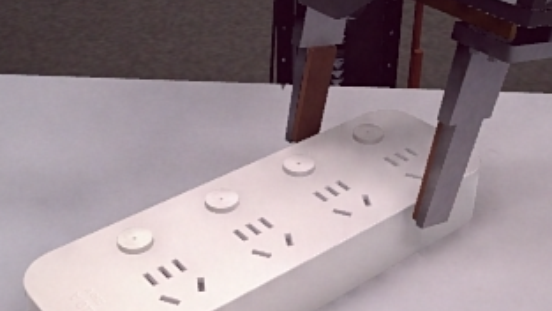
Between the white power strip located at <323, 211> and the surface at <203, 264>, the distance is 0.058 metres.
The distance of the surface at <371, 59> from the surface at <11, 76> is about 0.561 metres.
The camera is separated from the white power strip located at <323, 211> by 0.349 metres.
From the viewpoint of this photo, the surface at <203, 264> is 0.321 metres away.
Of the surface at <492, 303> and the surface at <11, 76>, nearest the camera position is the surface at <492, 303>.
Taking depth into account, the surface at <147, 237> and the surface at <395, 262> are 0.109 metres apart.
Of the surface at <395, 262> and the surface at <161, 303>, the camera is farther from the surface at <395, 262>.
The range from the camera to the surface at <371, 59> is 1.000 metres.
